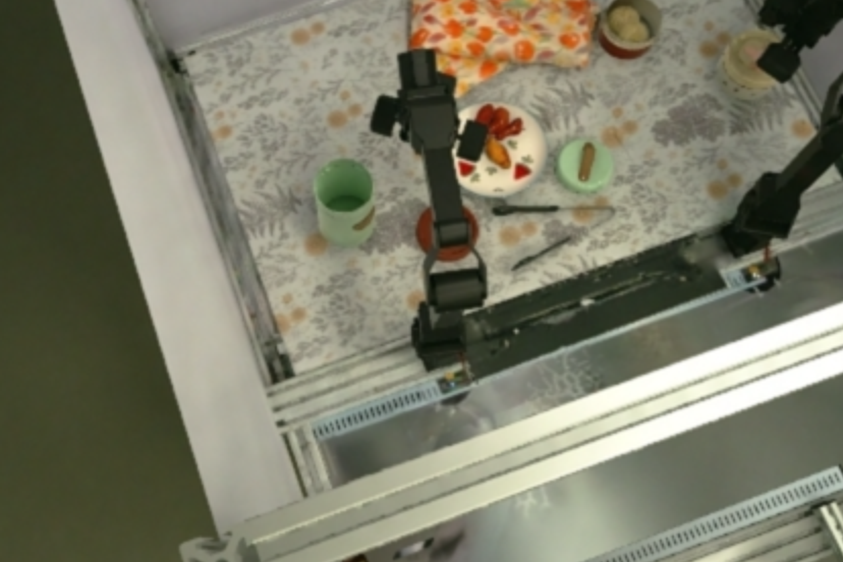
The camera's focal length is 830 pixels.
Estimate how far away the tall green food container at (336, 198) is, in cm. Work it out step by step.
Actual size ≈ 10.2 cm
Opposite edges: (316, 203), (374, 203)
Size in the image = 374 - 316 = 58 px
Depth = focal length · actual size / size in the image = 830 · 10.2 / 58 = 146.0 cm
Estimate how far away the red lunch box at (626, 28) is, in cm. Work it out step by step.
Actual size ≈ 12.9 cm
Opposite edges: (605, 50), (653, 3)
Size in the image = √((653 - 605)² + (50 - 3)²) = 67 px
Depth = focal length · actual size / size in the image = 830 · 12.9 / 67 = 159.8 cm
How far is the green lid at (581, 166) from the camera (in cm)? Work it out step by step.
Actual size ≈ 11.1 cm
Opposite edges: (553, 166), (612, 166)
Size in the image = 612 - 553 = 59 px
Depth = focal length · actual size / size in the image = 830 · 11.1 / 59 = 156.2 cm
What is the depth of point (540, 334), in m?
1.524
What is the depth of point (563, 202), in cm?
159.4
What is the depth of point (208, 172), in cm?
168.0
